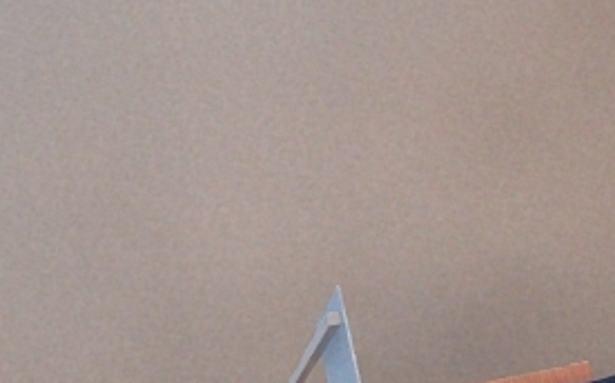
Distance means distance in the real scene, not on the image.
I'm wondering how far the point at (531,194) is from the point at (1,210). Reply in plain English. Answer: Taking depth into account, the point at (1,210) and the point at (531,194) are 1.24 meters apart.
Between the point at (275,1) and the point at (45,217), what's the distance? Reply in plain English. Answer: A string stretched from the point at (275,1) to the point at (45,217) would measure 0.77 meters.
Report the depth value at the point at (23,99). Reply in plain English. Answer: Looking through the camera, the point at (23,99) is about 2.47 meters away.
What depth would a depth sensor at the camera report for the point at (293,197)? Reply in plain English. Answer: From the viewpoint of this photo, the point at (293,197) is 2.46 meters away.
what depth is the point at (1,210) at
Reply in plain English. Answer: Measured from the camera, the point at (1,210) is 2.38 meters away.
